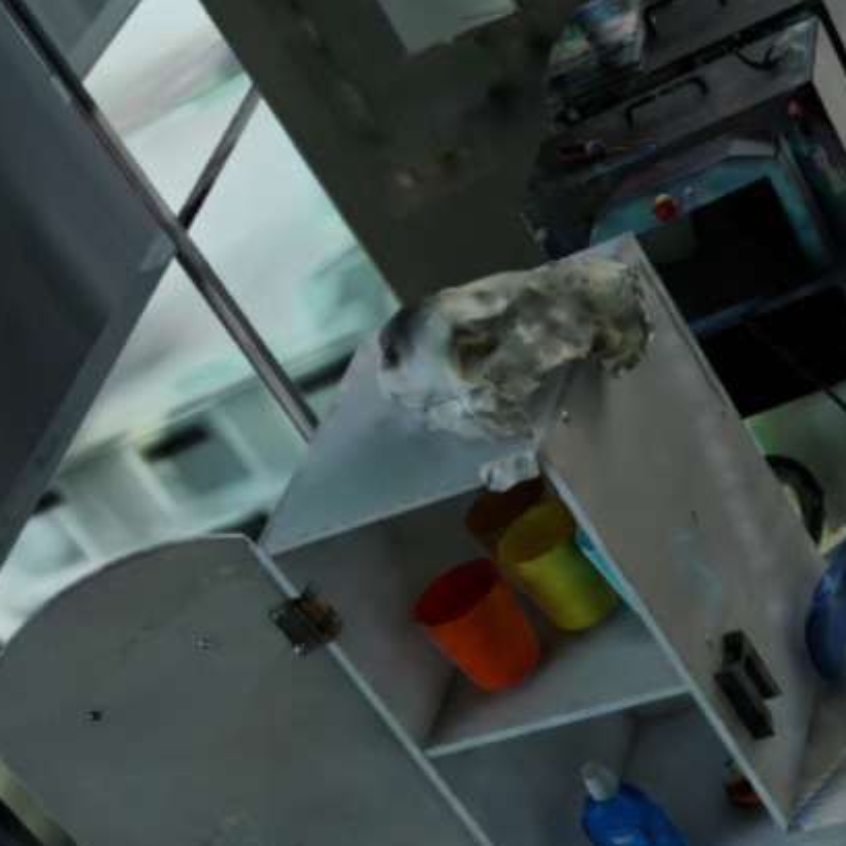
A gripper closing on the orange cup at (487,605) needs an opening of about 0.07m.
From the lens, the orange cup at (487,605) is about 1.56m away.
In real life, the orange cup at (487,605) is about 0.10m long.
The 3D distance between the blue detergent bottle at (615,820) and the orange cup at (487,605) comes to 0.23m.
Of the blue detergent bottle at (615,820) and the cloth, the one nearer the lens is the cloth.
